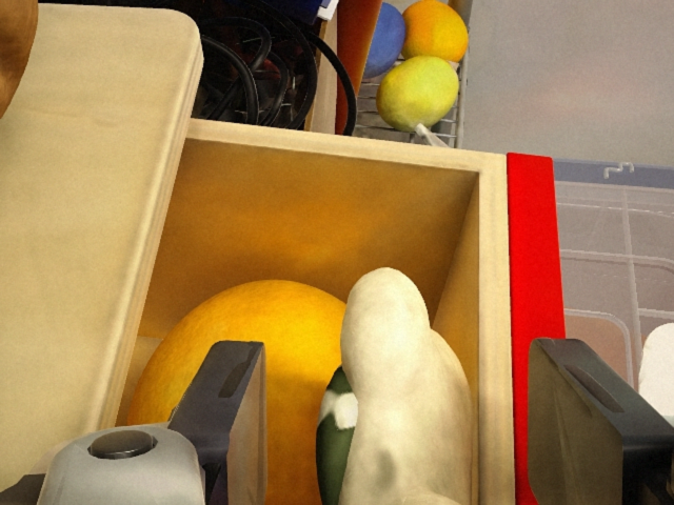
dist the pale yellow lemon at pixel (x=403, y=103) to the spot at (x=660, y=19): 359 mm.
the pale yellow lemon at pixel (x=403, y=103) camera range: 711 mm.
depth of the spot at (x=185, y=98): 146 mm.
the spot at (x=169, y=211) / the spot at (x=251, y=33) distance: 398 mm.
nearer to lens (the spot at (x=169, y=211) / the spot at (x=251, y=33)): The spot at (x=169, y=211).
